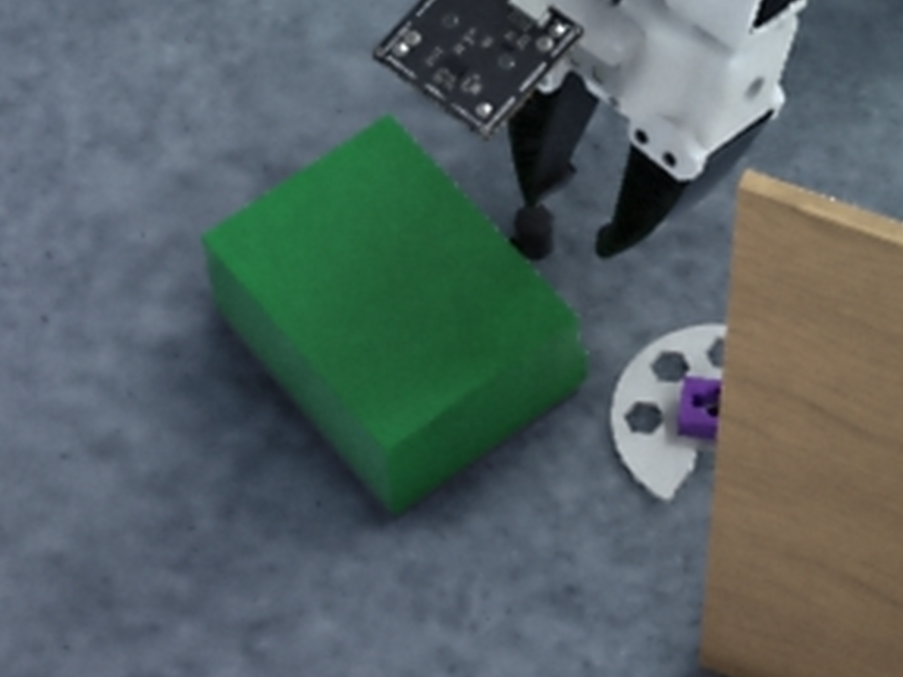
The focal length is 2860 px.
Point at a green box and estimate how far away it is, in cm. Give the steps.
Pixel: (424, 362)
Endpoints: (313, 160), (510, 441)
Span in pixels = √((510 − 313)² + (441 − 160)²) = 343 px
True span ≈ 10.3 cm
Distance = focal length × true span ÷ span in pixels = 2860 × 10.3 ÷ 343 = 85.9 cm
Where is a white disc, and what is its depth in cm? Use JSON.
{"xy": [660, 468], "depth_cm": 84.9}
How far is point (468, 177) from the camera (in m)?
0.908
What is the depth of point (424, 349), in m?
0.824
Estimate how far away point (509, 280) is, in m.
0.834
